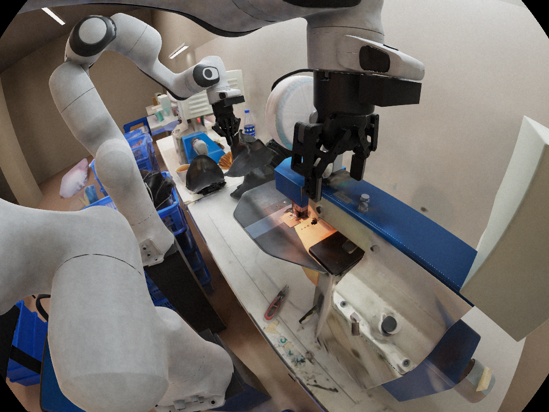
The real-world distance between point (354, 124) and point (87, 73) is approximately five hundred ninety-nine millimetres.
Relative to the camera, point (87, 73) sits at a depth of three hundred twenty-eight millimetres.
Point (439, 263) lies at roughly two hundred sixteen millimetres from the camera.
The estimated depth of point (517, 235) from the camera is one hundred nine millimetres.
For point (354, 124) versus point (293, 292), closer to the camera is point (354, 124).
As far as I can tell, point (450, 263) is two hundred twelve millimetres from the camera.
The z-distance from the camera to point (316, 133) is two hundred twenty millimetres.
The distance separating point (439, 263) and point (517, 235) is roughly one hundred seventeen millimetres.
